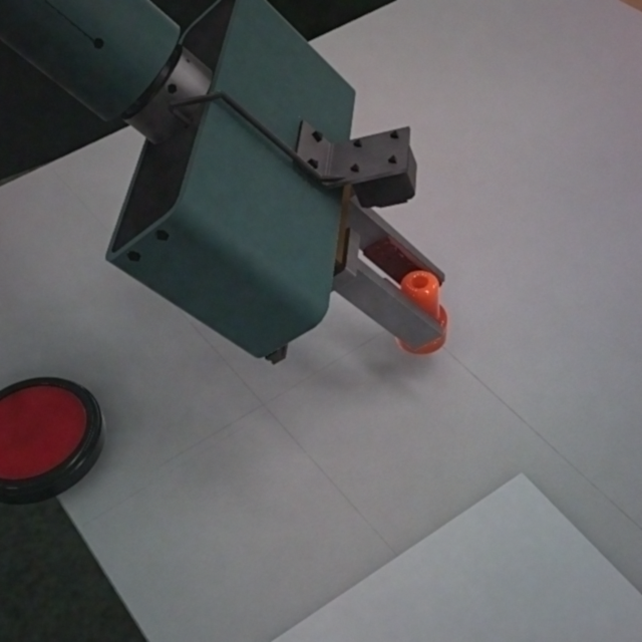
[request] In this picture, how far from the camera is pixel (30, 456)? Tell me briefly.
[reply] About 46.9 cm from the camera.
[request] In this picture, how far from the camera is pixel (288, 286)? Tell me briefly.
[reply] About 36.5 cm from the camera.
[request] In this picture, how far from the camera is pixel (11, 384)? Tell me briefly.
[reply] About 49.9 cm from the camera.
